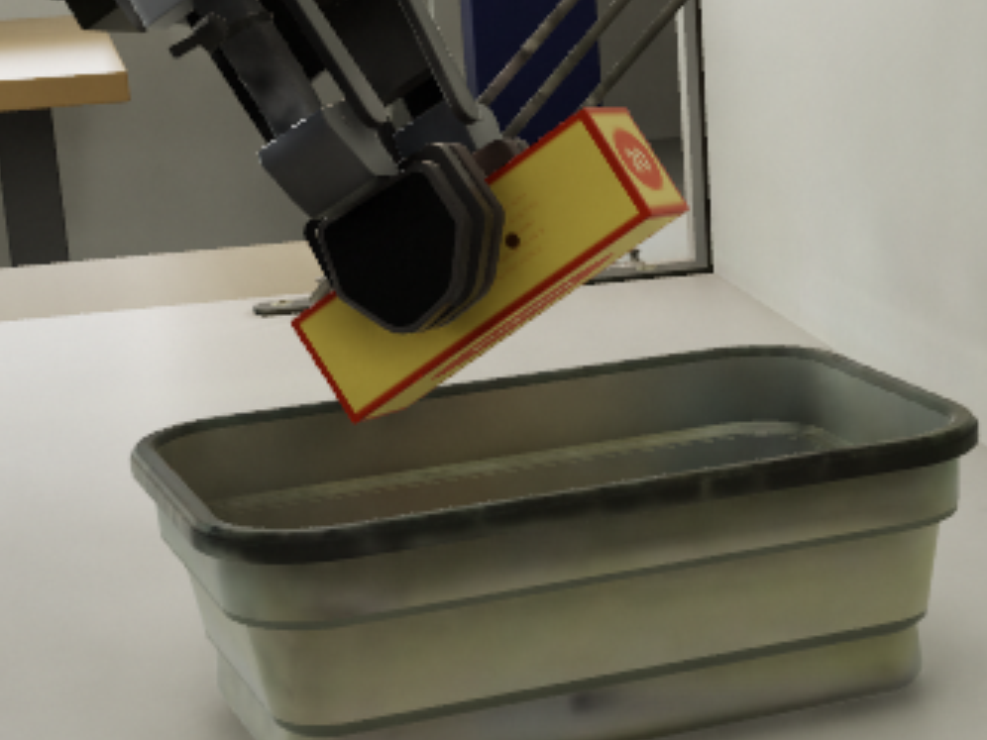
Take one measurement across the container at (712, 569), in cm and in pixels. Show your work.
Physical size ~ 16.0 cm
Opposite edges: (202, 619), (953, 512)
Size in pixels = sqrt((953 - 202)**2 + (619 - 512)**2) = 759 px
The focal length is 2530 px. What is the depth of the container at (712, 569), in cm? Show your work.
Depth = focal length * physical size / size in pixels = 2530 * 16.0 / 759 = 53.3 cm
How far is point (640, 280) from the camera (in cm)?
104.4
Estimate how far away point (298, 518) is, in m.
0.583
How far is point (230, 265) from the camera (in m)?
1.231
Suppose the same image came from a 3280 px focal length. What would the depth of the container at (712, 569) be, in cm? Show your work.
Depth = focal length * physical size / size in pixels = 3280 * 16.0 / 759 = 69.1 cm
